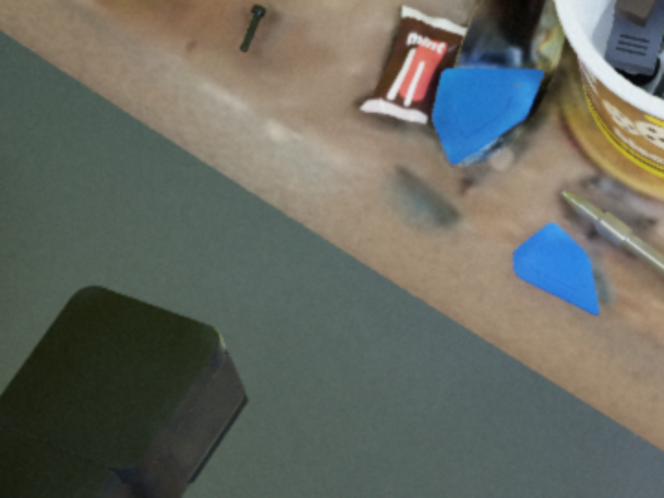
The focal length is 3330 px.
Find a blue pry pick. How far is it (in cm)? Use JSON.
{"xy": [460, 111], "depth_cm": 110.0}
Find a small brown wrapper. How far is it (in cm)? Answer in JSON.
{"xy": [432, 43], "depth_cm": 111.9}
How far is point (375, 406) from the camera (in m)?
1.06
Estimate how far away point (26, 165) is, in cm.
110.5
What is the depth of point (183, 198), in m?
1.10
